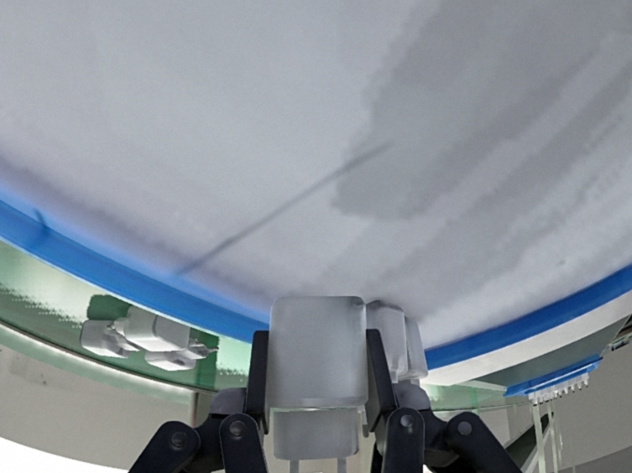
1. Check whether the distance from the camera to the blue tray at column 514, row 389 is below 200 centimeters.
Yes.
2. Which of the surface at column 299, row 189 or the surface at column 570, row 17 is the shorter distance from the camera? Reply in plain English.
When the surface at column 299, row 189 and the surface at column 570, row 17 are compared by distance to the camera, the closer is the surface at column 570, row 17.
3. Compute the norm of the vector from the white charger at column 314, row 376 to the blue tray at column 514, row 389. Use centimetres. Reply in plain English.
Between the white charger at column 314, row 376 and the blue tray at column 514, row 389, the distance is 103.9 centimeters.
